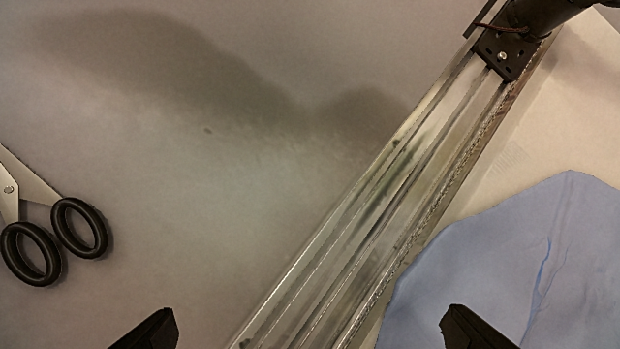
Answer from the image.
straight-line distance the surface at column 413, row 147 to the scissors located at column 37, row 190	34.7 centimetres.
nearer of the scissors located at column 37, row 190 and the surface at column 413, row 147	The scissors located at column 37, row 190.
the surface at column 157, row 263 vs the surface at column 351, row 64 farther	The surface at column 351, row 64.
